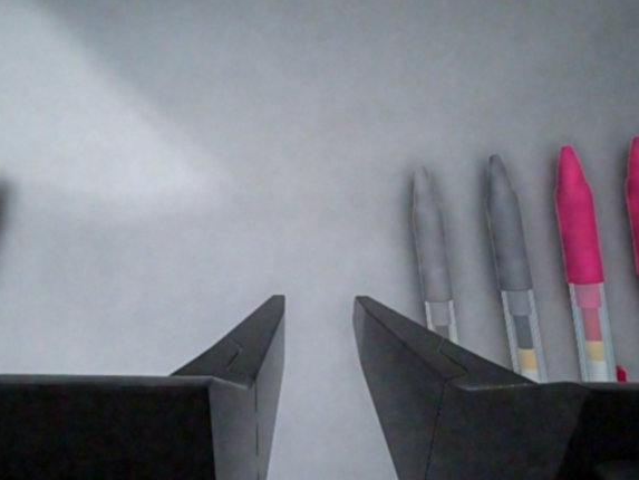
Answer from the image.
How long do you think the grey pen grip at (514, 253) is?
5.8 centimetres

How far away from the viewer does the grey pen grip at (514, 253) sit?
13.3 centimetres

